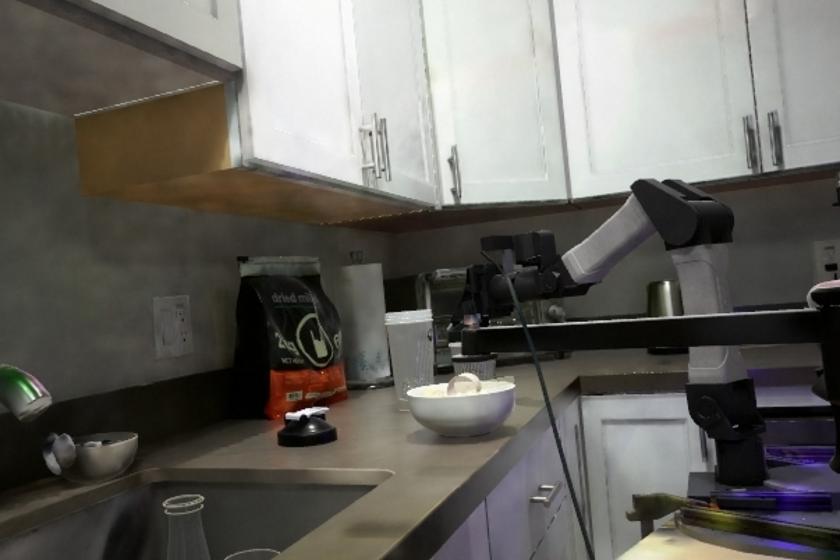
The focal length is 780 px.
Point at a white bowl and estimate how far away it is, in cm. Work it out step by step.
Pixel: (479, 415)
Endpoints: (409, 410), (513, 410)
Size in pixels = 513 - 409 = 104 px
Actual size: about 15.2 cm
Depth = focal length * actual size / size in pixels = 780 * 15.2 / 104 = 114.0 cm
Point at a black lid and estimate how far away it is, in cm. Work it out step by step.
Pixel: (312, 422)
Endpoints: (284, 427), (335, 427)
Size in pixels = 335 - 284 = 51 px
Actual size: about 8.1 cm
Depth = focal length * actual size / size in pixels = 780 * 8.1 / 51 = 123.9 cm
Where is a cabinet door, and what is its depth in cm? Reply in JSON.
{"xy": [296, 82], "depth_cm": 131.7}
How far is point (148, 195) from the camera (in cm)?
136.1
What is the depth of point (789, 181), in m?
2.11
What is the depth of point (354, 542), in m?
0.70
